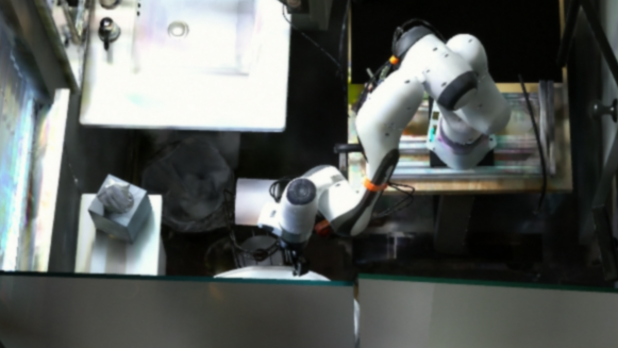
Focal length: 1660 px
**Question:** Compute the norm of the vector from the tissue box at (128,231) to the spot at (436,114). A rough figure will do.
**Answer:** 87 cm

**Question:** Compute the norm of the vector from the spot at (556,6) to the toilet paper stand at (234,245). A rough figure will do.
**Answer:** 114 cm

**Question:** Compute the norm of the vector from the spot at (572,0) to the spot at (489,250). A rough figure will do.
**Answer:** 103 cm

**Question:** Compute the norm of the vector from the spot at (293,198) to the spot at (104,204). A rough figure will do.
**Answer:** 61 cm

